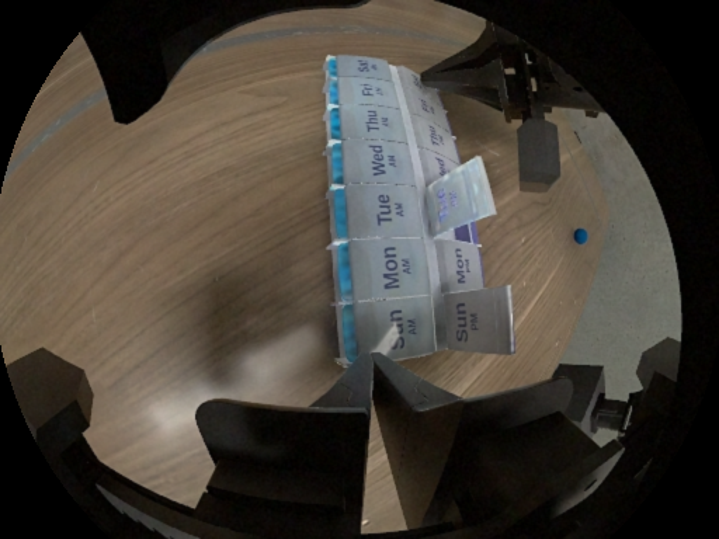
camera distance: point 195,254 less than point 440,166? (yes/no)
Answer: Yes.
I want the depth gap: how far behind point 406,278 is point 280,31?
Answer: 3.2 cm.
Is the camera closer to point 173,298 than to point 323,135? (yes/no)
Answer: Yes.
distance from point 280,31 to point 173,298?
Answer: 25.7 cm.
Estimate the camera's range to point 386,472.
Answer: 13.4 cm.
